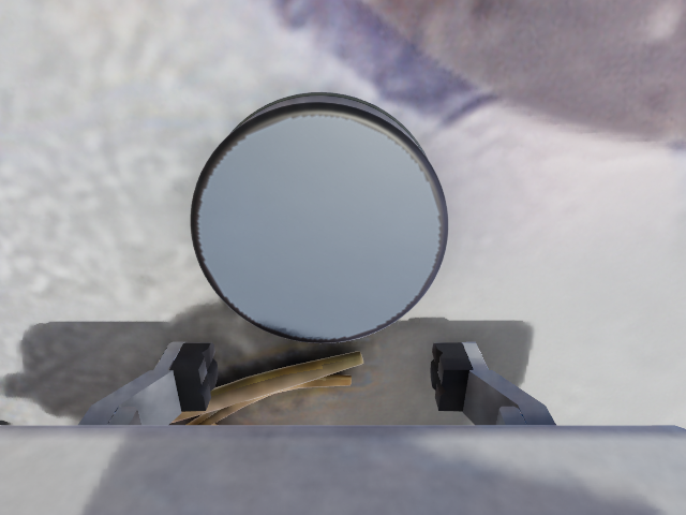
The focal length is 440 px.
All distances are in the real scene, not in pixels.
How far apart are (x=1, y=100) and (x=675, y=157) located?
0.225m

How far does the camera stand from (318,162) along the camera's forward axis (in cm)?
12.7

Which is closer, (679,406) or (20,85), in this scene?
(20,85)

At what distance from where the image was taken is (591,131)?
148 millimetres

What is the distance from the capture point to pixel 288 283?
0.144 m

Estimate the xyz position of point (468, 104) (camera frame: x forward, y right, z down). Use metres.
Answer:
(0.144, 0.041, -0.050)

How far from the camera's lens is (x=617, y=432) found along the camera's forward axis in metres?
0.107

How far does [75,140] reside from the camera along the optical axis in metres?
0.149

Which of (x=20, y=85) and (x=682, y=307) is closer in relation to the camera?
(x=20, y=85)

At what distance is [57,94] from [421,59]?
4.60 inches

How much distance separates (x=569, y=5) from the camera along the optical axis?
0.132m

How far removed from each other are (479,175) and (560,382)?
0.104m

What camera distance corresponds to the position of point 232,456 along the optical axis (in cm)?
10.1

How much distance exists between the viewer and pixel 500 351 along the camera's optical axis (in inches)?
7.37

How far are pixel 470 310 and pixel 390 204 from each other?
7.0 centimetres

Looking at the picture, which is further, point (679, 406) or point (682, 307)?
point (679, 406)

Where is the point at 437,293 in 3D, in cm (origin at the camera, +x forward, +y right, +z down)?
(17.5, 3.7, 1.4)
